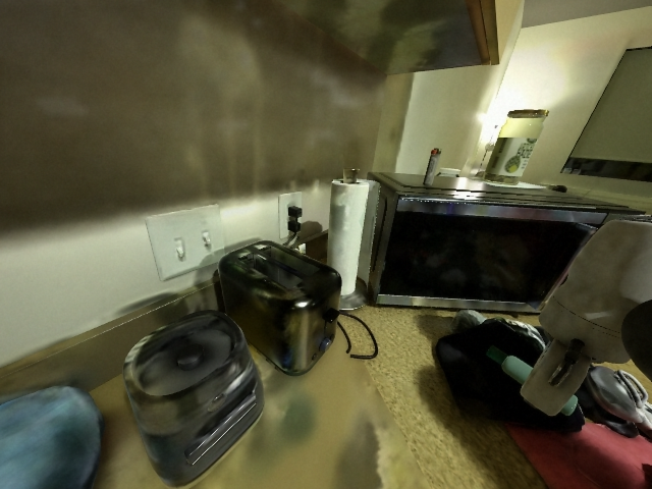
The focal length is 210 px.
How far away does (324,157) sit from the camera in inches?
24.22

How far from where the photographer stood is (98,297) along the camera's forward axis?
1.046ft

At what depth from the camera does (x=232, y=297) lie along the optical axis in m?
0.397

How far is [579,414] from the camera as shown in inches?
12.92

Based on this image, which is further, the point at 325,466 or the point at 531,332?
the point at 531,332

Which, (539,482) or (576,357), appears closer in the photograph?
(576,357)

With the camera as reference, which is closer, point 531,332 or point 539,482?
point 539,482

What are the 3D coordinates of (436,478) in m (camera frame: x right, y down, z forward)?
(0.143, 0.302, 0.272)

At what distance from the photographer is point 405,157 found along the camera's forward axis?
1.121 meters

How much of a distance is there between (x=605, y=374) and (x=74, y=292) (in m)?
0.818

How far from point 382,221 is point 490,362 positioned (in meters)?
0.343

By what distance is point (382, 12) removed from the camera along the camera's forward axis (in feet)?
1.285

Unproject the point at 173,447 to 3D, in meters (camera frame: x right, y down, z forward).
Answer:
(-0.157, 0.209, 0.217)

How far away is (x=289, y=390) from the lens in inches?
13.91

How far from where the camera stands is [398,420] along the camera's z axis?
32.6cm

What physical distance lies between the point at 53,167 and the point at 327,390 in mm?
481

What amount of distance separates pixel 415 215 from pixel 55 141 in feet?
1.743

